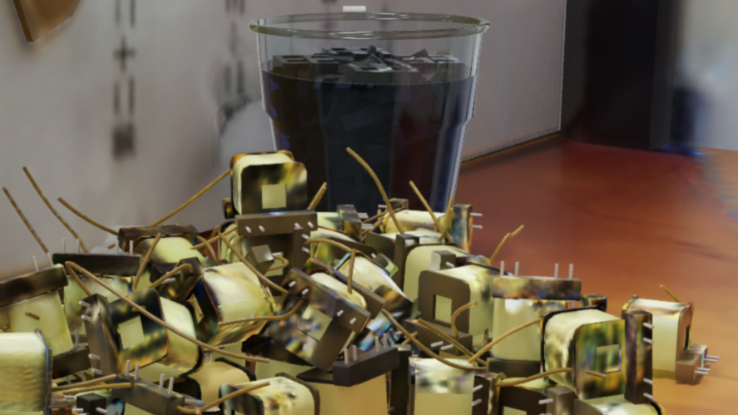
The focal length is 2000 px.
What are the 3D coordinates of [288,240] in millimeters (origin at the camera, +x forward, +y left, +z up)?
(422, 17, -7)

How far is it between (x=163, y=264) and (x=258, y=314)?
2.9cm

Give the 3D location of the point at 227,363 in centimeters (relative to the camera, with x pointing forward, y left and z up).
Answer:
(38.5, 2.7, -3.0)

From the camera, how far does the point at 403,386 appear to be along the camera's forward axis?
0.393 m

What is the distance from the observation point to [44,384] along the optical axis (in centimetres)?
34.2

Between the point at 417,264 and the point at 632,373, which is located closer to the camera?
the point at 632,373

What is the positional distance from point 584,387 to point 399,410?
1.74 inches

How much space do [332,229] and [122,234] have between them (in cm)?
5.1

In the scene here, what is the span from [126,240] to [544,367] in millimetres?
93

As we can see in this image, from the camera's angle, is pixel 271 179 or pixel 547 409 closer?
pixel 547 409

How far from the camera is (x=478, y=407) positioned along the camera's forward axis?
376 millimetres

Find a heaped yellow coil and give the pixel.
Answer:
(27, 296)

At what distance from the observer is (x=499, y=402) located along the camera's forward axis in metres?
0.378

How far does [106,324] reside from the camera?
366 millimetres

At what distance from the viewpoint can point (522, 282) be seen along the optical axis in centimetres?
38.0

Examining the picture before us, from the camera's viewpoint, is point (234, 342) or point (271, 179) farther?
point (271, 179)

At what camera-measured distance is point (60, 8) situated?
0.482m

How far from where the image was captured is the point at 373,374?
0.376 meters
